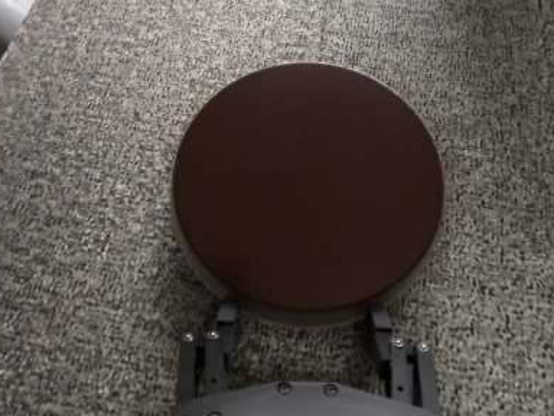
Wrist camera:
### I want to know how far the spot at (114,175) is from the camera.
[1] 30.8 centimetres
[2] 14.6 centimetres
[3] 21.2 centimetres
[3] 21.2 centimetres

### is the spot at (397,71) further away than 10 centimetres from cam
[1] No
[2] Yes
[2] Yes

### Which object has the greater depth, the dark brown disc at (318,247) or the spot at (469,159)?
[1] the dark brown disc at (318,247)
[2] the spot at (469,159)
[2] the spot at (469,159)

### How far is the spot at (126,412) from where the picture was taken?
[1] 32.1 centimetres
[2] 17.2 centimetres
[2] 17.2 centimetres

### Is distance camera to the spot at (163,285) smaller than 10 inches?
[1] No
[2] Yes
[2] Yes

